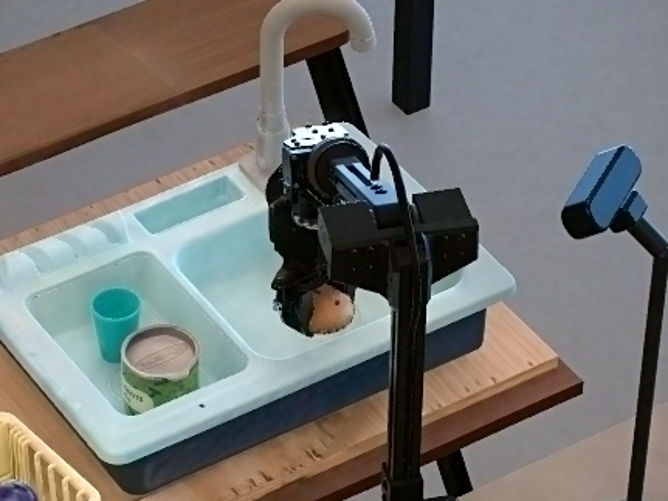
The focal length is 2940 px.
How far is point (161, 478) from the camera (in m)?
2.347
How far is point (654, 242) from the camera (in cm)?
213.3
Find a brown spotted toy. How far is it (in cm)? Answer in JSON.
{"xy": [335, 303], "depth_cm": 237.6}
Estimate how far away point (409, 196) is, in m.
2.508
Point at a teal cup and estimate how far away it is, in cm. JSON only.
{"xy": [123, 317], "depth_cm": 243.9}
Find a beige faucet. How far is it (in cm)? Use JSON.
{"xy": [363, 34], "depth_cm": 243.4}
